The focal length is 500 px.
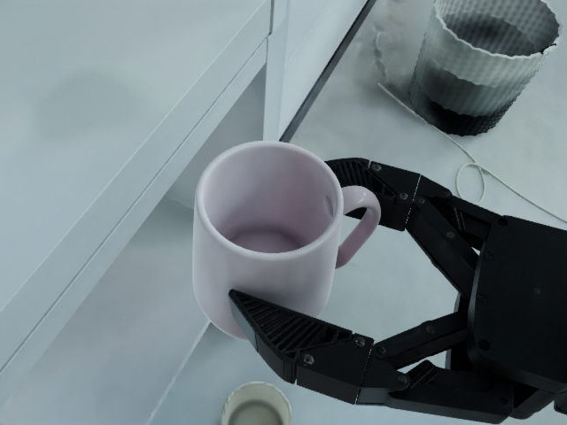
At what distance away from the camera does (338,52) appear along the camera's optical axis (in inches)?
82.36

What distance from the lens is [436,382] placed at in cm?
22.8

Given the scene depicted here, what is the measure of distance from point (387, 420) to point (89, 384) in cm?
41.7

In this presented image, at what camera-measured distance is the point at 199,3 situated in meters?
0.272

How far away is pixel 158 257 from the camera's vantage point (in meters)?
0.498

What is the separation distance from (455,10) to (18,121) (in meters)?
2.002

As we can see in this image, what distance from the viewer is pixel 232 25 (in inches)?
10.43

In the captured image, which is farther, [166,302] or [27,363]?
[166,302]

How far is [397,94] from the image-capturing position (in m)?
2.090

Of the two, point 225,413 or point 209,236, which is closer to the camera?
point 209,236

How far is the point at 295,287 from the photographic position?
247mm

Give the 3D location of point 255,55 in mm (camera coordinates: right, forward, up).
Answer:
(-17, 297, 93)

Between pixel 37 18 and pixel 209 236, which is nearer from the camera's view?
pixel 209 236

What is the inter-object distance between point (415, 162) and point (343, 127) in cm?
31.0

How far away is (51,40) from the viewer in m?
0.249

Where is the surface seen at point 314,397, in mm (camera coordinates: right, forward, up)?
(42, 687, -253)

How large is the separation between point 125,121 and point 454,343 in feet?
0.622
